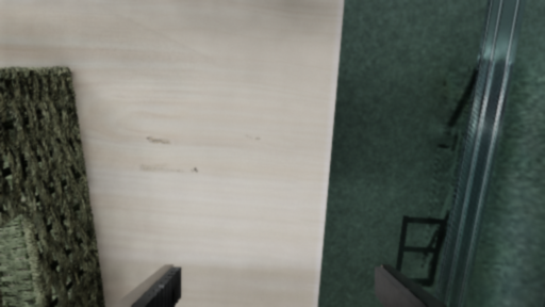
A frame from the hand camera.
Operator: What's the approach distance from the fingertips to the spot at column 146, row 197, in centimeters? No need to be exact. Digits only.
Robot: 17
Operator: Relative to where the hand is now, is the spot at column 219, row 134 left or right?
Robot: left
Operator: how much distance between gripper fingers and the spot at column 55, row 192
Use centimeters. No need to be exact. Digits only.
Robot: 21
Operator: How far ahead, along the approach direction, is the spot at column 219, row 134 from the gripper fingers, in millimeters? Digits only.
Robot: 162
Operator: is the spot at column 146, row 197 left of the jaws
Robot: Yes.
